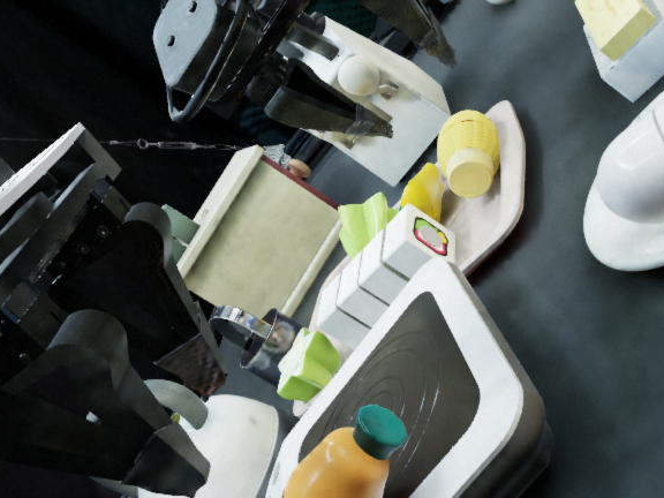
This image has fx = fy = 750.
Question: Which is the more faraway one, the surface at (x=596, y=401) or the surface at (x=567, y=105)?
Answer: The surface at (x=567, y=105) is farther.

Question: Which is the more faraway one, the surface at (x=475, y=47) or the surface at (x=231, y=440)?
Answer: The surface at (x=475, y=47) is farther.

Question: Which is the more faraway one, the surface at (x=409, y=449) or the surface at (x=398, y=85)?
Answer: The surface at (x=398, y=85) is farther.

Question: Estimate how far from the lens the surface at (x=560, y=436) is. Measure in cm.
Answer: Roughly 28.1 centimetres.

